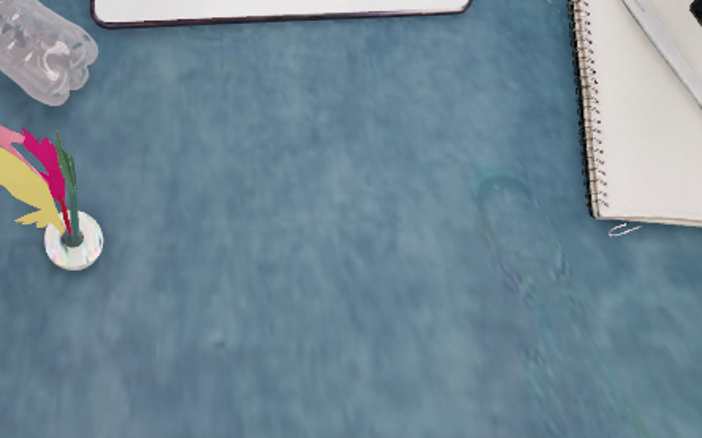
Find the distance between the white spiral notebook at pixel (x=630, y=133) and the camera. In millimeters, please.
849 mm

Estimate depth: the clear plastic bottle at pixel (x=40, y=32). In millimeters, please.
740 mm

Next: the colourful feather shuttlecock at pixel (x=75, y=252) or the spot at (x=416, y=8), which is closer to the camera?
the colourful feather shuttlecock at pixel (x=75, y=252)

